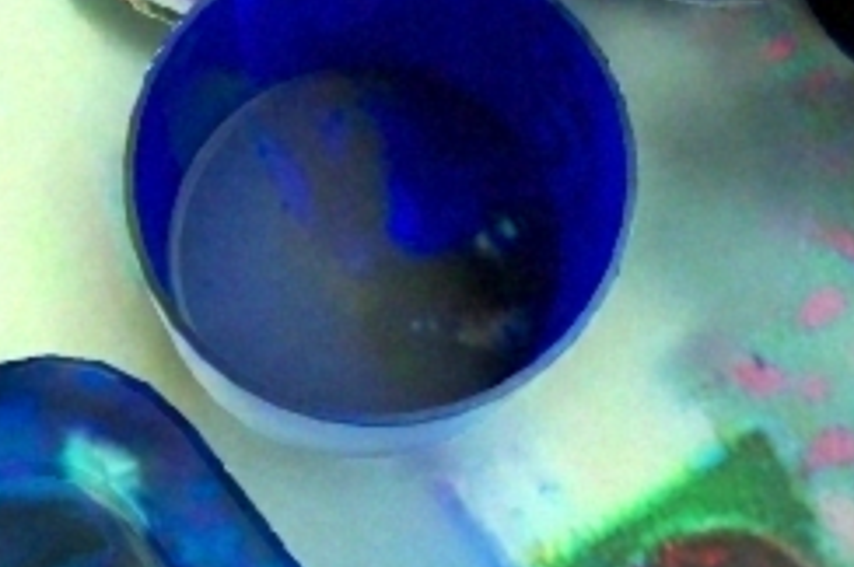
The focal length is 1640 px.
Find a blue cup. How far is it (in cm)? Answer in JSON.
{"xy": [379, 176], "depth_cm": 26.1}
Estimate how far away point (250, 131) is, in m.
0.262
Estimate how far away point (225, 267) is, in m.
0.259
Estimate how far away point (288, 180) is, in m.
0.261
